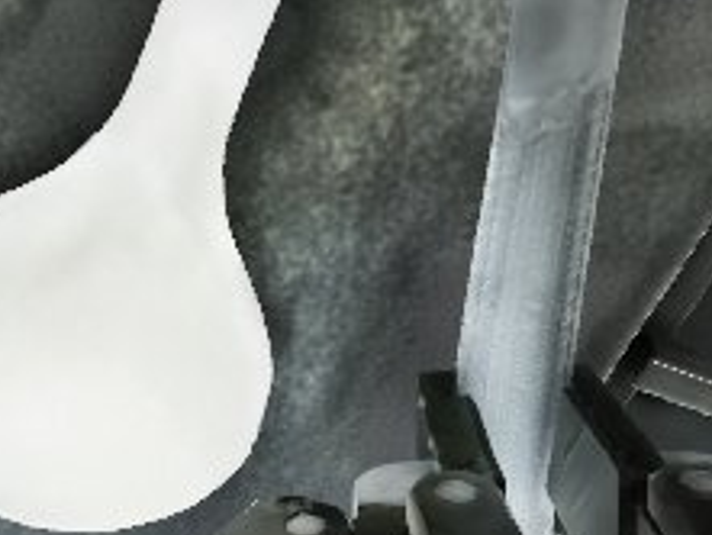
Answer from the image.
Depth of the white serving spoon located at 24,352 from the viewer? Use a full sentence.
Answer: From where the picture was taken, the white serving spoon located at 24,352 is about 0.228 meters away.
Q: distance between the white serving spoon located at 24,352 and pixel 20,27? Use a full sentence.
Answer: Between the white serving spoon located at 24,352 and pixel 20,27, the distance is 0.072 meters.
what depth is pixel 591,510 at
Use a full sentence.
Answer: The image puts pixel 591,510 at a depth of 0.148 meters.
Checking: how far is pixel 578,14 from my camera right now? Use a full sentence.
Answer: The z-distance from the camera to pixel 578,14 is 0.118 meters.
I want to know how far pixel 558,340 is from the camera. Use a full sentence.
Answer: Pixel 558,340 has a depth from the camera of 0.153 meters.
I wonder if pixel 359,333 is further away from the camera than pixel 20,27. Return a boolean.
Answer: True
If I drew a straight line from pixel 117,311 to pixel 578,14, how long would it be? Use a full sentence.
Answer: A straight line from pixel 117,311 to pixel 578,14 would be 0.144 meters long.
